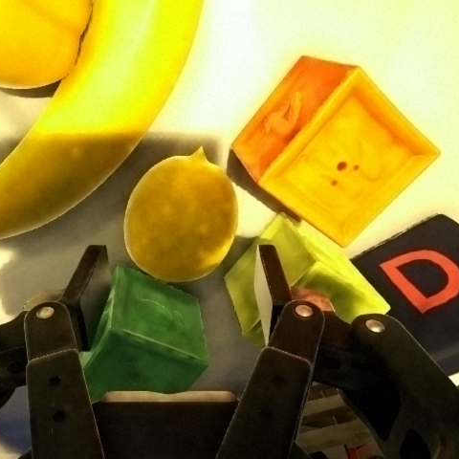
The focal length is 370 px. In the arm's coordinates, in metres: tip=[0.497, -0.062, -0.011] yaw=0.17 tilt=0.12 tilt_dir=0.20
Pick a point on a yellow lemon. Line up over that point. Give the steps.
Yellow lemon: pixel (197, 194)
Spot straight below the gripper: (175, 207)
Error right in the picture ≈ 0.006 m
Error up in the picture ≈ 0.025 m
Picture right, in the arm's axes = (cos(yaw), sin(yaw)) = (cos(0.17), sin(0.17)) = (0.986, 0.169)
Picture up, in the arm's axes = (-sin(yaw), cos(yaw)) = (-0.169, 0.986)
Move = error right * picture right + error up * picture up = 0.006 * (0.986, 0.169) + 0.025 * (-0.169, 0.986) = (0.002, 0.026) m
New position = tip + move = (0.497, -0.062) + (0.002, 0.026) = (0.499, -0.036) m
Length of the move = sqrt(0.002^2 + 0.026^2) = 0.026 m
Lined up to begin with (within 0.02 m)? 0.026 >= 0.02, so no
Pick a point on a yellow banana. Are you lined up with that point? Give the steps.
Yellow banana: pixel (144, 61)
Spot straight below the gripper: (175, 207)
Error right in the picture ≈ -0.012 m
Error up in the picture ≈ 0.074 m
Picture right, in the arm's axes = (cos(yaw), sin(yaw)) = (cos(0.17), sin(0.17)) = (0.986, 0.169)
Picture up, in the arm's axes = (-sin(yaw), cos(yaw)) = (-0.169, 0.986)
Move = error right * picture right + error up * picture up = -0.012 * (0.986, 0.169) + 0.074 * (-0.169, 0.986) = (-0.024, 0.071) m
New position = tip + move = (0.497, -0.062) + (-0.024, 0.071) = (0.473, 0.009) m
Length of the move = sqrt((-0.024)^2 + 0.071^2) = 0.075 m
Lined up (within 0.02 m)? 0.075 >= 0.02, so no
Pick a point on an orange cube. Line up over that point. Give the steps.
Orange cube: pixel (346, 167)
Spot straight below the gripper: (175, 207)
Error right in the picture ≈ 0.065 m
Error up in the picture ≈ 0.037 m
Picture right, in the arm's axes = (cos(yaw), sin(yaw)) = (cos(0.17), sin(0.17)) = (0.986, 0.169)
Picture up, in the arm's axes = (-sin(yaw), cos(yaw)) = (-0.169, 0.986)
Move = error right * picture right + error up * picture up = 0.065 * (0.986, 0.169) + 0.037 * (-0.169, 0.986) = (0.058, 0.047) m
New position = tip + move = (0.497, -0.062) + (0.058, 0.047) = (0.555, -0.015) m
Length of the move = sqrt(0.058^2 + 0.047^2) = 0.075 m
Lined up to begin with (within 0.02 m)? 0.075 >= 0.02, so no
